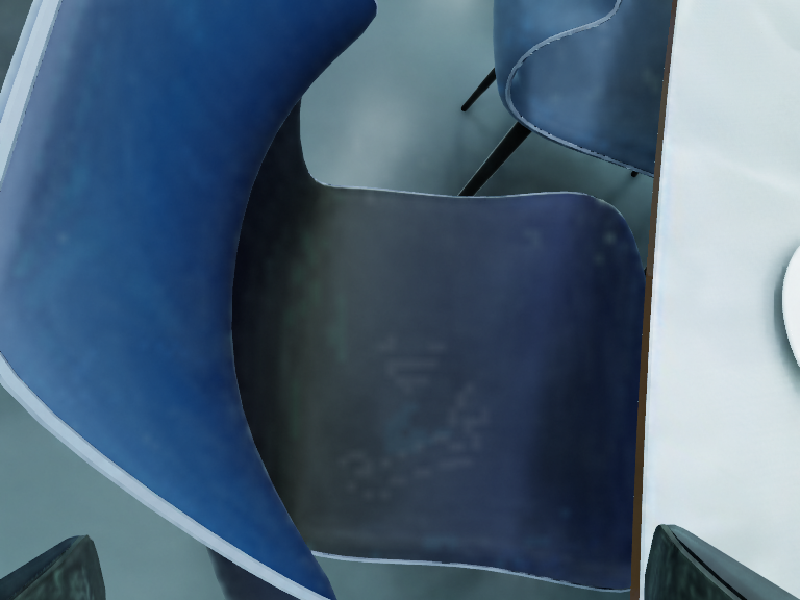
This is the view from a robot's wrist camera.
What's the depth to pixel (280, 26)? Use millimetres. 437 mm.
How far forward is pixel (90, 225), measured from the fingertips along where the gripper points? Use millimetres. 209 mm.
How far is pixel (90, 225) laterally from where the fingertips are? Use millimetres. Left 128 mm.
Is pixel (203, 7) left or right of the robot hand? Left.
how far till the fingertips are even with pixel (203, 7)
Use millimetres. 349 mm.
What's the left-right and up-down distance between where the gripper is pointing and pixel (280, 26)? Use millimetres. Left 64 mm / up 82 mm.
